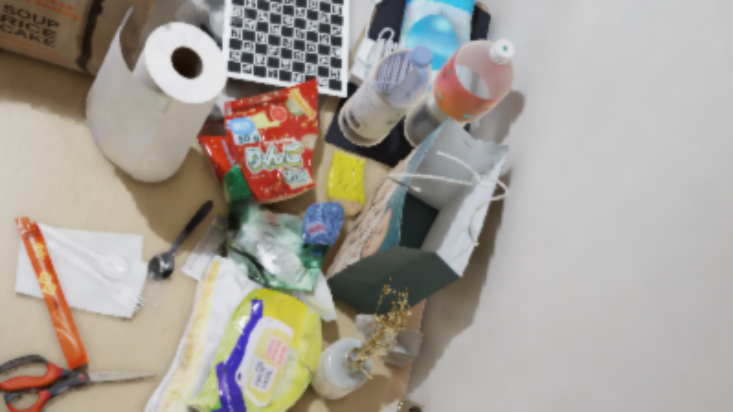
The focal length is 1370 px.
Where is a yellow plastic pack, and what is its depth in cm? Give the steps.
Pixel: (269, 331)
Opposite edges: (227, 323), (315, 371)
Size in pixels = √((315 - 227)² + (371 - 323)²) = 100 px
Real size ≈ 13.9 cm
Depth = focal length × real size / size in pixels = 1370 × 13.9 / 100 = 190.4 cm
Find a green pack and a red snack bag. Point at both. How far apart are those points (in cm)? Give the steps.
Green pack: pixel (294, 262), depth ≈ 195.4 cm
Red snack bag: pixel (283, 120), depth ≈ 202.3 cm
Offset in the image plane ≈ 20.3 cm
Depth offset = 202.3 - 195.4 = 6.9 cm
Total distance = √(offset in the image plane² + depth offset²) = √(20.3² + 6.9²) = 21.4 cm
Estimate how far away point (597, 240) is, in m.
1.565
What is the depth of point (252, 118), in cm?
200.9
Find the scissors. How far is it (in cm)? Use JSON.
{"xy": [87, 379], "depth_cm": 182.4}
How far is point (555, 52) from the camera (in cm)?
195.0
